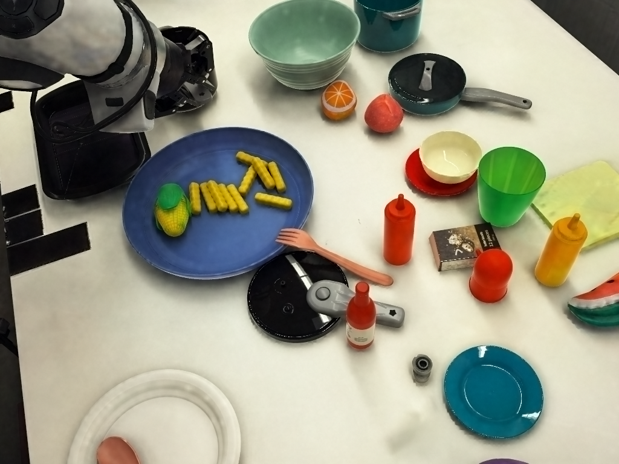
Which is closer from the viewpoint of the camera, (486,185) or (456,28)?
(486,185)

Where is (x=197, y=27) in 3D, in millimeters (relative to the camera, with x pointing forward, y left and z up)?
(1047, 201, 367)

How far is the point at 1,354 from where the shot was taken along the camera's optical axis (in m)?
1.562

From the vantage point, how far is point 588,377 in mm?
612

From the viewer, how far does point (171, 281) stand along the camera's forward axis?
0.729 meters

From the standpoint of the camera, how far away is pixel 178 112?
91.6cm

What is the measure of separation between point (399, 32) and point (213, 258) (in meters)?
0.473

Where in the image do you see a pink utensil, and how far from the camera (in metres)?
(298, 242), 0.695 metres

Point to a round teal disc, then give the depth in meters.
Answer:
[506,392], 0.608 meters

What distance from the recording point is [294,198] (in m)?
0.781

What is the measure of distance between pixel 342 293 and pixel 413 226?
0.369ft

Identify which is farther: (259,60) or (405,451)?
(259,60)

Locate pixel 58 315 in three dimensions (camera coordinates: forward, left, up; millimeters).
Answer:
(714, 306, -102)

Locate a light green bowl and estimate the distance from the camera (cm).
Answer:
(296,49), 95.4 cm

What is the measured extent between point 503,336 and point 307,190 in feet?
0.989

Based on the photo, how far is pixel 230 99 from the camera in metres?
0.922

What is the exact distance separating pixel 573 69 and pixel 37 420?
0.876 meters

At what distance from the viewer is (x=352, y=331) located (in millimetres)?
623

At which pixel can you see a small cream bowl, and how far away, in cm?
(453, 159), 79.4 cm

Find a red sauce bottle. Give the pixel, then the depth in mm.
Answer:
(361, 304), 587 mm

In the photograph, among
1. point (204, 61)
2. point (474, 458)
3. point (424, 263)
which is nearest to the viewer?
point (474, 458)

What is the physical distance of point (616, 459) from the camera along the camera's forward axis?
56.3cm
